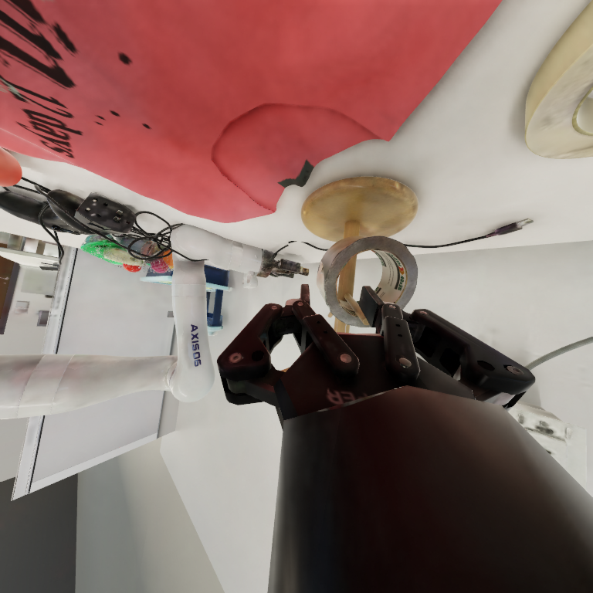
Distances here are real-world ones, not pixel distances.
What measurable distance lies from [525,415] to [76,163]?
61.4 cm

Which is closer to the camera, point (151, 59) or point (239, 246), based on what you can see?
point (151, 59)

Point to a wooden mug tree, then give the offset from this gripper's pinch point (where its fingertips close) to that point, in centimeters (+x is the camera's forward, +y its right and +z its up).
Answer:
(362, 215), offset (7.5, 5.7, 11.1)

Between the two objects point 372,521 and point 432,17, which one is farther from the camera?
point 432,17

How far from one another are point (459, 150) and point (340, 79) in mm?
126

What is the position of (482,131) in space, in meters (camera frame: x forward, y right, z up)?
(0.138, 0.146, 0.129)

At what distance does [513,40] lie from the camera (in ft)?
0.31

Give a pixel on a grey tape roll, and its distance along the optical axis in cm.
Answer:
(333, 260), 18.0 cm

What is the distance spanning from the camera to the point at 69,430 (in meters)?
0.81

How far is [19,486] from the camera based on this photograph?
0.71 meters

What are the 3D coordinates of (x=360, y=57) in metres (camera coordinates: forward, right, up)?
(0.096, 0.035, 0.131)

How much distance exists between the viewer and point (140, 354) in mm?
1011

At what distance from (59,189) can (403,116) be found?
0.51m

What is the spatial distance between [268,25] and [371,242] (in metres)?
0.15

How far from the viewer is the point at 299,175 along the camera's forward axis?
185 millimetres

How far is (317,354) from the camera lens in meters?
0.09

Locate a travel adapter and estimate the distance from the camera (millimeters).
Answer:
(93,210), 294 millimeters

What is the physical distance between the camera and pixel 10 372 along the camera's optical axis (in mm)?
251

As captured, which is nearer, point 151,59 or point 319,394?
point 319,394

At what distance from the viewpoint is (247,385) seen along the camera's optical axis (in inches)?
3.14
